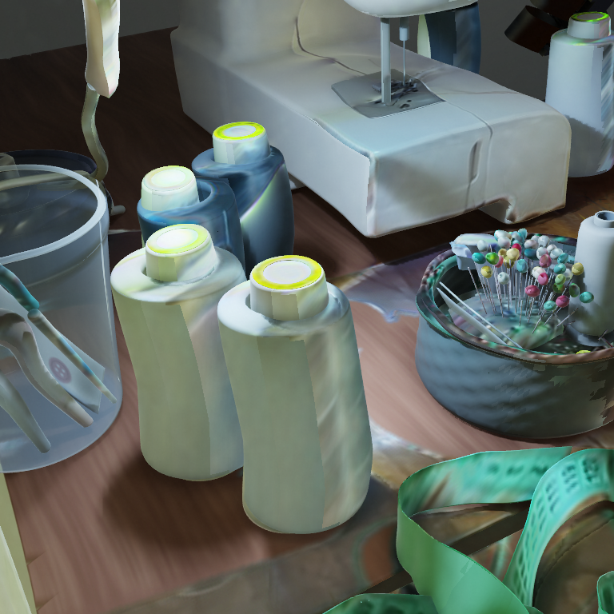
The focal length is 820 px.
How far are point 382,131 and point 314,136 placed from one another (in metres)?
0.054

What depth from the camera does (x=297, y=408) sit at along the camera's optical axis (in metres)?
0.314

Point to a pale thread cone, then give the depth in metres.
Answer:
(308, 367), 0.305 metres

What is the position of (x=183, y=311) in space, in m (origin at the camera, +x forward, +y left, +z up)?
(0.328, 0.049, -0.002)

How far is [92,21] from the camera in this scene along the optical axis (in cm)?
31.5

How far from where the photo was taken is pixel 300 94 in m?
0.581

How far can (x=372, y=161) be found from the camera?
1.590ft

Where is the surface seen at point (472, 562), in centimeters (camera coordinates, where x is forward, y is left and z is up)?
(29.4, -5.9, -9.1)

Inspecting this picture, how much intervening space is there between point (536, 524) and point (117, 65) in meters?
0.258

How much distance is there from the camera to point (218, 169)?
0.431m

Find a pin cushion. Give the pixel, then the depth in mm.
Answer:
(489, 308), 420 mm

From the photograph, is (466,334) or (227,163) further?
(227,163)

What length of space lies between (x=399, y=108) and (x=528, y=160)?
92mm

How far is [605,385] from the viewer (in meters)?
0.379

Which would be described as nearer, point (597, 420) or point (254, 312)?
point (254, 312)

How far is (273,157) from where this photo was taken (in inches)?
17.33

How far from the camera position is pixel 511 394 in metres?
0.381

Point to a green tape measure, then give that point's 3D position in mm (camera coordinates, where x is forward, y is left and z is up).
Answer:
(439, 571), at (305, -49, -98)

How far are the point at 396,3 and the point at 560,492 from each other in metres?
0.291

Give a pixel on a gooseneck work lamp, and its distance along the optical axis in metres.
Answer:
(97, 22), 0.308 metres

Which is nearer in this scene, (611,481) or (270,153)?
(611,481)
